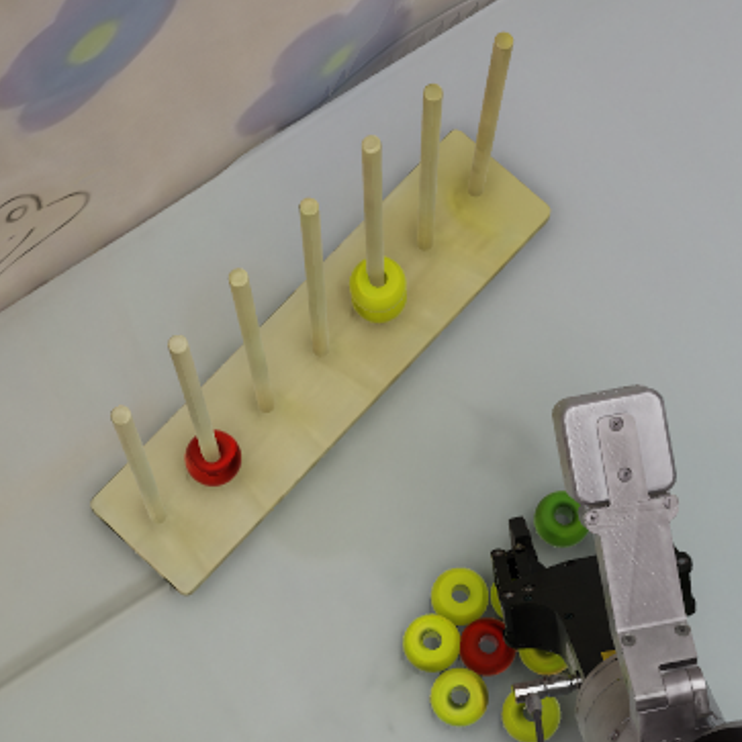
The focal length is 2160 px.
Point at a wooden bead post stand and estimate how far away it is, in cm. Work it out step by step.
Location: (266, 405)
Endpoints: (116, 533), (494, 136)
Apparent span = sqrt((494 - 116)^2 + (533 - 136)^2) = 548 px
Physical span ≈ 27.1 cm
Depth = focal length * physical span / apparent span = 2160 * 27.1 / 548 = 106.8 cm
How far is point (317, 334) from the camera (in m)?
1.060
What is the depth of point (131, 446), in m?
0.913
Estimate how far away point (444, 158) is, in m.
1.125
